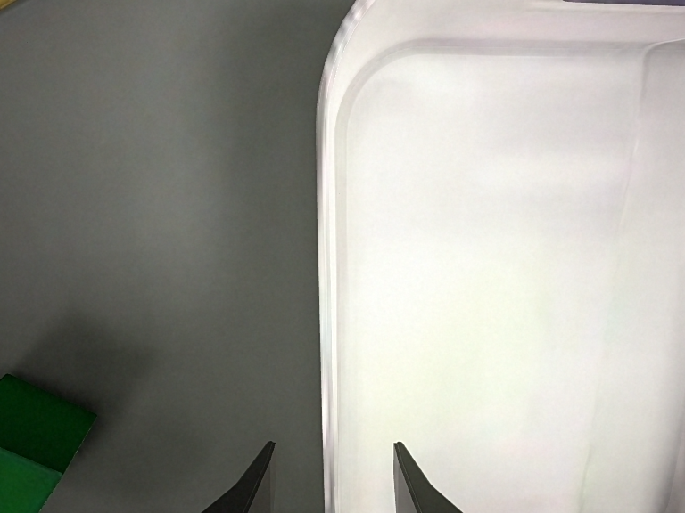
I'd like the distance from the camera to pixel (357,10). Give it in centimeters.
Roughly 10.0 cm.
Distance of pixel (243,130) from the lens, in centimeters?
I'd say 19.0 cm.
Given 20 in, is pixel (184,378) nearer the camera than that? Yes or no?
Yes
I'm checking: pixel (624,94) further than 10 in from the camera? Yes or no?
No
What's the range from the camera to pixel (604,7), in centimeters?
It's roughly 15.0 cm from the lens.
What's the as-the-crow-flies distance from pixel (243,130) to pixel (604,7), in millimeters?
Around 127 mm, point to point.
